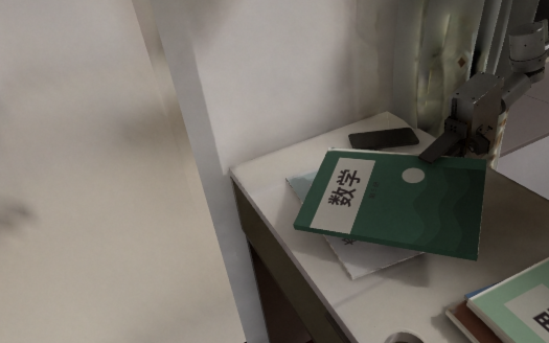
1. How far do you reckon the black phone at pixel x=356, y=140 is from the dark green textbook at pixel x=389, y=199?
0.292 metres.
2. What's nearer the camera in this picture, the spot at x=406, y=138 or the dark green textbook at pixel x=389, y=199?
The dark green textbook at pixel x=389, y=199.
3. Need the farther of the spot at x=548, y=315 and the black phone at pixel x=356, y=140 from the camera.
The black phone at pixel x=356, y=140.
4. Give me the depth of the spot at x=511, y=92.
0.679 metres.
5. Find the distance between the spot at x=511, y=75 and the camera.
0.705 metres.
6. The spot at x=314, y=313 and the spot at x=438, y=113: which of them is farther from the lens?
The spot at x=438, y=113.
